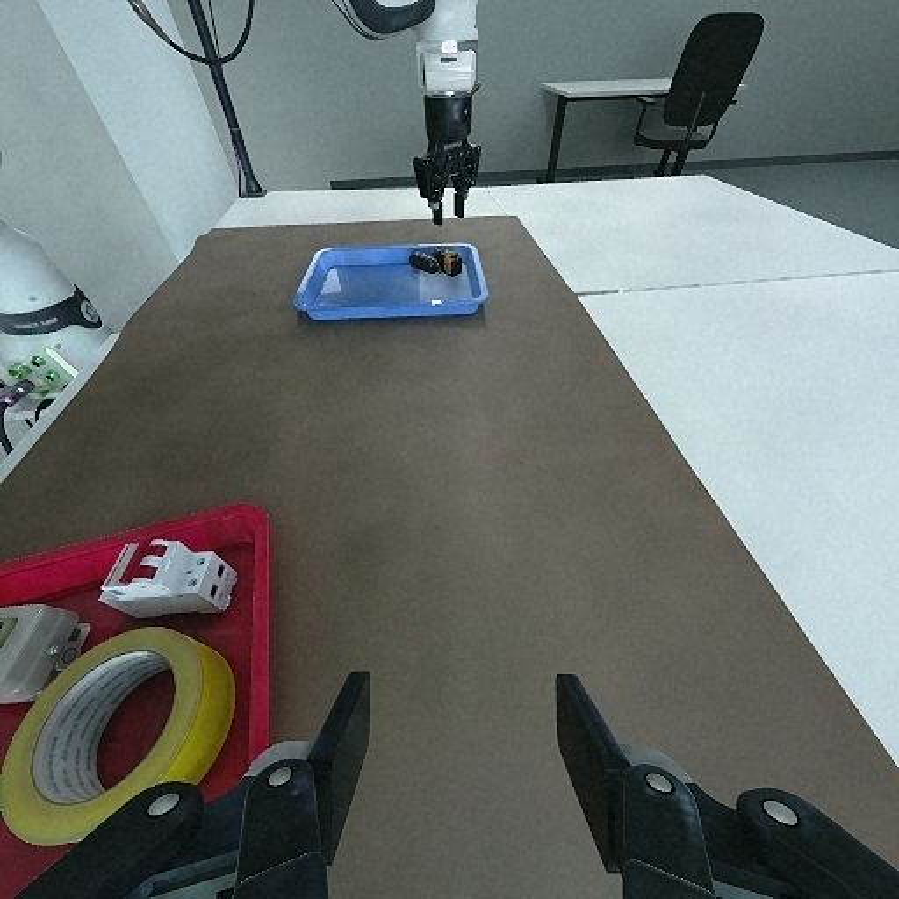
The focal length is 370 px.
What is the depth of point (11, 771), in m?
0.220
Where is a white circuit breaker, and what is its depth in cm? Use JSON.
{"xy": [172, 566], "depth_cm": 29.1}
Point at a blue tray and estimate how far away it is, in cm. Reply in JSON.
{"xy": [380, 292], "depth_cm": 70.4}
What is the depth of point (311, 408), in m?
0.506
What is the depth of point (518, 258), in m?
0.814
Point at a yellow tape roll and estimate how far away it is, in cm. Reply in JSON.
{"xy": [72, 806], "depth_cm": 20.9}
